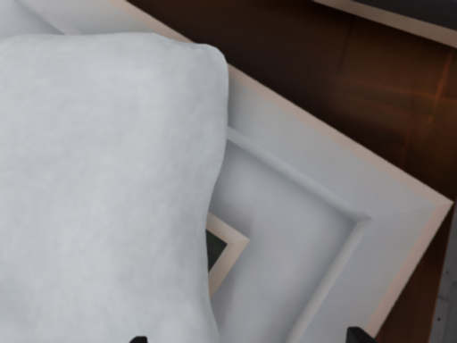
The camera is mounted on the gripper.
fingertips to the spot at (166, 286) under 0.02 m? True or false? False
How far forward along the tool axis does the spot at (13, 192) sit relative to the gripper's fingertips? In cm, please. ~4.5 cm
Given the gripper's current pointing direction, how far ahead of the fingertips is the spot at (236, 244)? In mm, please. ~58 mm
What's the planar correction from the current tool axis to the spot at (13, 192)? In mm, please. 80 mm left, 23 mm up
